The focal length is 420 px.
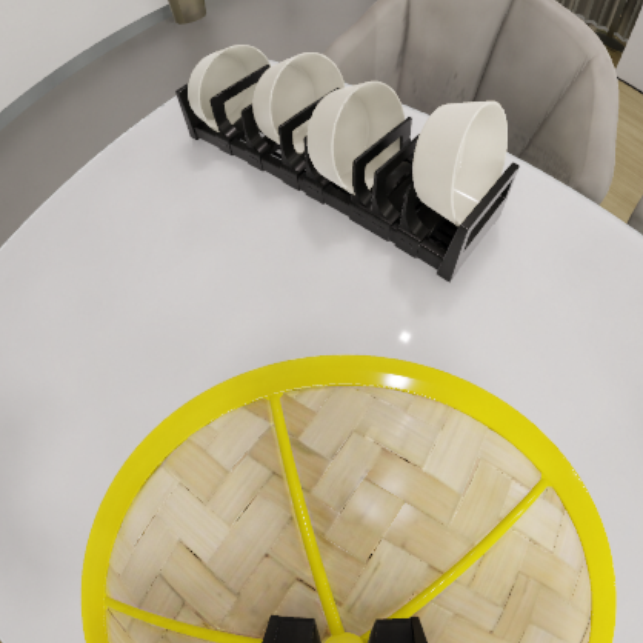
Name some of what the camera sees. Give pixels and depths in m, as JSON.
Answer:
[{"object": "black bowl rack", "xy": [405, 222], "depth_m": 0.369}]

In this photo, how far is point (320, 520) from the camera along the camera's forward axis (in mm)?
122

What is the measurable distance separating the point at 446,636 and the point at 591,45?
63.5 centimetres

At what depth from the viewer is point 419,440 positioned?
0.140 metres

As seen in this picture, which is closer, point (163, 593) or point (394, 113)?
point (163, 593)

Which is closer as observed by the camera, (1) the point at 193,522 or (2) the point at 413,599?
(2) the point at 413,599

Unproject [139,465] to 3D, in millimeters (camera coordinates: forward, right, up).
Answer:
(147, -72, -55)

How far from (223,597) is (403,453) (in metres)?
0.078

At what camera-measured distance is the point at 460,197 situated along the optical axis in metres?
0.373

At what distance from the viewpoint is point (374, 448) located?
0.138m

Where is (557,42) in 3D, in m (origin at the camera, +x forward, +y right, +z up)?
(0.429, 0.317, 0.395)

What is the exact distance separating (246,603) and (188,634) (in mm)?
25

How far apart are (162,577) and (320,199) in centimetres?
37.8

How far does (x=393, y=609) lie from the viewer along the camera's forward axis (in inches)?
4.08

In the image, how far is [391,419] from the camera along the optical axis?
14.6cm

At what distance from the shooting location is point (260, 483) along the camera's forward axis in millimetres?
133

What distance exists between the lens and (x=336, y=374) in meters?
0.160
